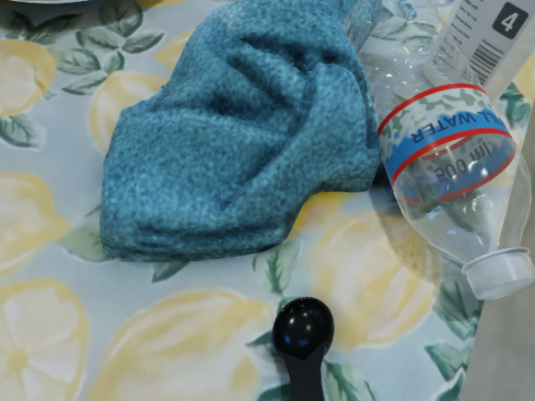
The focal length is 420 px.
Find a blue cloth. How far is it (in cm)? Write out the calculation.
Pixel: (238, 77)
Endpoints: (235, 0), (241, 256)
Span in pixels = √((241 − 235)² + (256 − 0)²) = 256 px
Actual span ≈ 15.0 cm
Distance from the camera = focal length × actual span ÷ span in pixels = 420 × 15.0 ÷ 256 = 24.6 cm
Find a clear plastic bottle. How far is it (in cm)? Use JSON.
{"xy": [437, 183], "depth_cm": 20.5}
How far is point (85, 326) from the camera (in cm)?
21.1
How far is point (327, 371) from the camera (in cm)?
20.7
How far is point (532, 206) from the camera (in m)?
1.171
